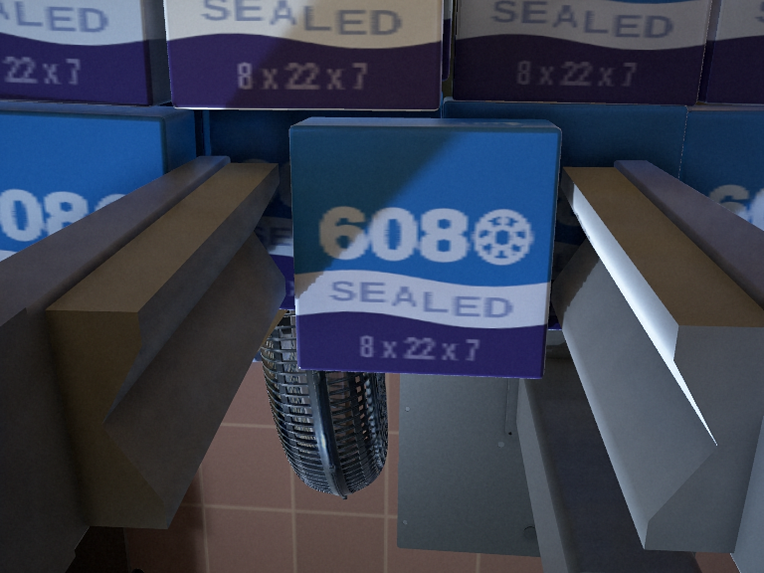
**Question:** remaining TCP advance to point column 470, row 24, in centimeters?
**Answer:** Around 0.5 cm

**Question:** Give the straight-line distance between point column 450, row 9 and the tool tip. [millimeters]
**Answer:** Around 32 mm

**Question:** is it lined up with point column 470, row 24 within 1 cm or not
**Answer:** No

